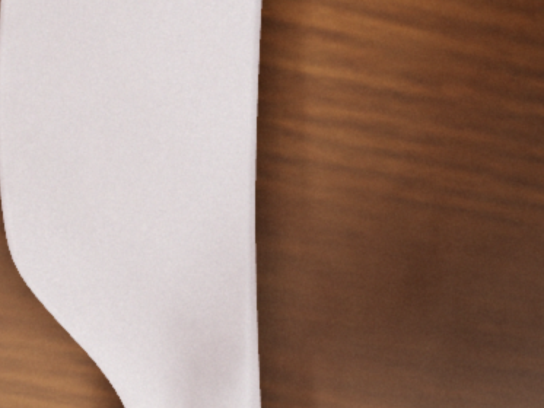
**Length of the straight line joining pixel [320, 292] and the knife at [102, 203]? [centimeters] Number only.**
2.2

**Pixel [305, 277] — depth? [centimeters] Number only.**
11.8

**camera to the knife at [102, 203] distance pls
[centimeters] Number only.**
10.9

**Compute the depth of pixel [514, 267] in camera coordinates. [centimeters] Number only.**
11.9

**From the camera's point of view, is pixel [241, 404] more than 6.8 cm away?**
Yes.

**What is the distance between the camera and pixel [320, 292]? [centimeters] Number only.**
11.8

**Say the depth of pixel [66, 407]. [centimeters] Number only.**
12.1

